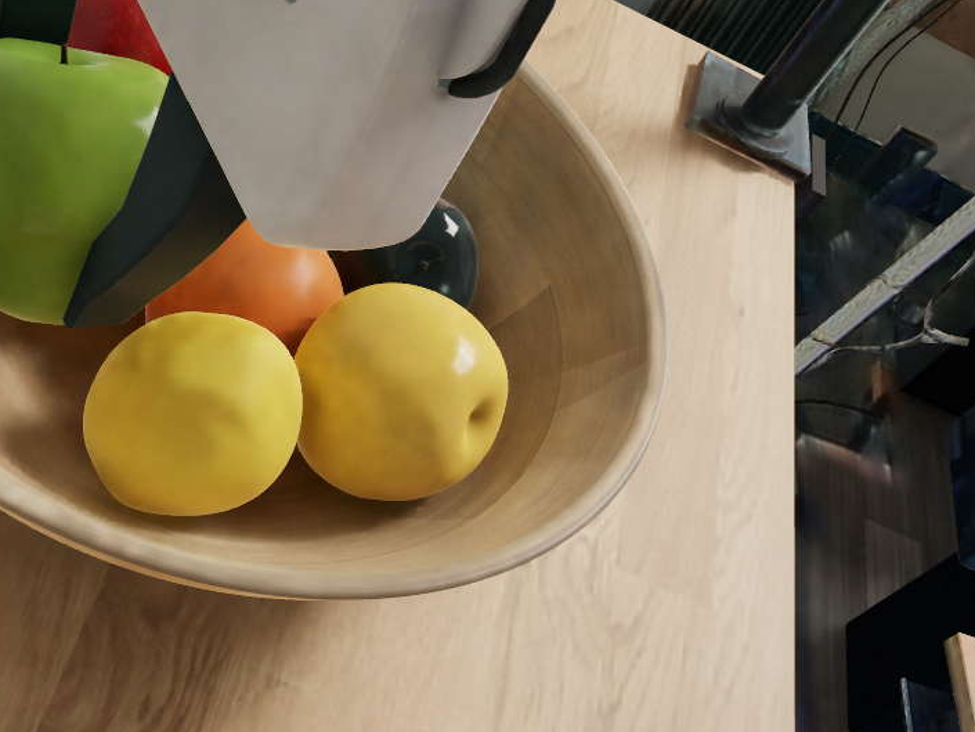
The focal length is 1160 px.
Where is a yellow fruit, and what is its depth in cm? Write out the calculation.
Position in the image: (425, 401)
Endpoints: (400, 283), (400, 500)
Size in the image = 500 - 283 = 217 px
Physical size: about 7.6 cm
Depth = focal length * physical size / size in the image = 1160 * 7.6 / 217 = 40.6 cm
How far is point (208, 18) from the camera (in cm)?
23.4
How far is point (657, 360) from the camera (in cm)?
43.5
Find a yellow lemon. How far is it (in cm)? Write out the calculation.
Position in the image: (235, 424)
Endpoints: (82, 413), (301, 413)
Size in the image = 301 - 82 = 219 px
Physical size: about 7.0 cm
Depth = focal length * physical size / size in the image = 1160 * 7.0 / 219 = 37.1 cm
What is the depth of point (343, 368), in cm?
38.9
